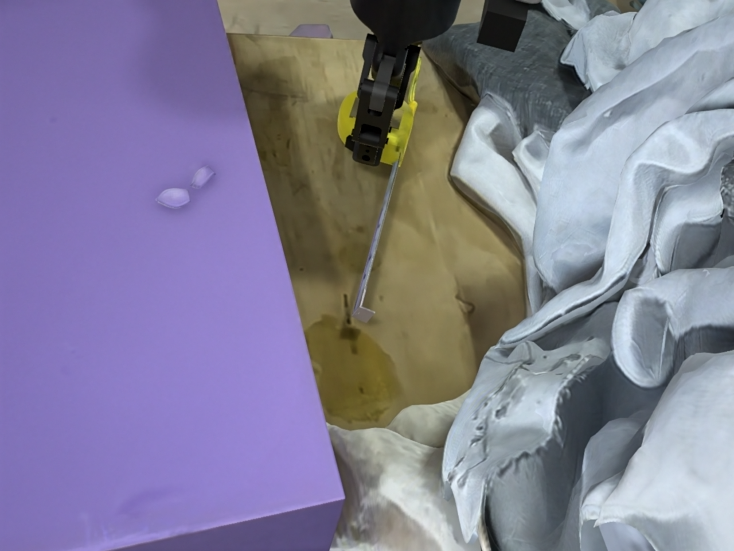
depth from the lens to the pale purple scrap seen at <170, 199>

420 mm.

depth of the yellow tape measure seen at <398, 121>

644 mm.

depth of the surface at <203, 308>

391 mm.

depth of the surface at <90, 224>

409 mm.

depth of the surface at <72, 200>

416 mm.

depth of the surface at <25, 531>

321 mm.

